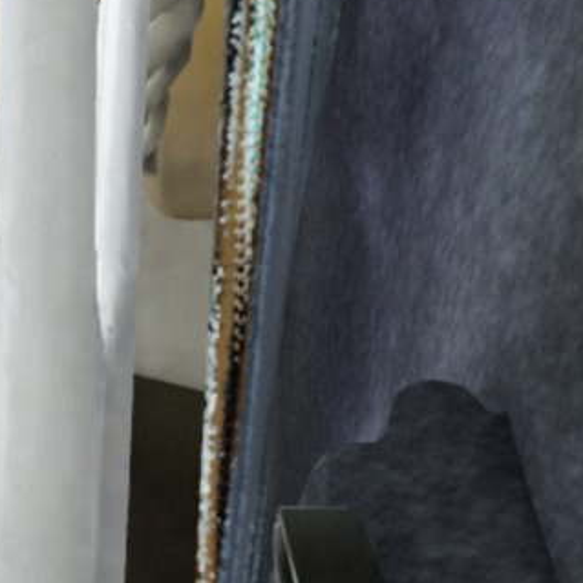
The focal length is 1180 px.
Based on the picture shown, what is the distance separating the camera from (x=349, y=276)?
175 mm

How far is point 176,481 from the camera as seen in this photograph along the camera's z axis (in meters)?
1.25

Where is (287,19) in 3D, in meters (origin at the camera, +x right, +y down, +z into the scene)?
(-0.001, -0.055, 0.249)

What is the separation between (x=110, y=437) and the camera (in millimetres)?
116

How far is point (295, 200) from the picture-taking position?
0.948 feet

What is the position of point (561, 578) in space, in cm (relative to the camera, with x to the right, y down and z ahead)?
(2.1, 2.2, 9.0)

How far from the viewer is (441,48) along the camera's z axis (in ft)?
0.45

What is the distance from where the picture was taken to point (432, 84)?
140 mm

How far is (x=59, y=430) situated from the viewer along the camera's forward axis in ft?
0.23

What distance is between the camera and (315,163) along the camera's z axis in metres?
0.20

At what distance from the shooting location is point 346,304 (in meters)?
0.18
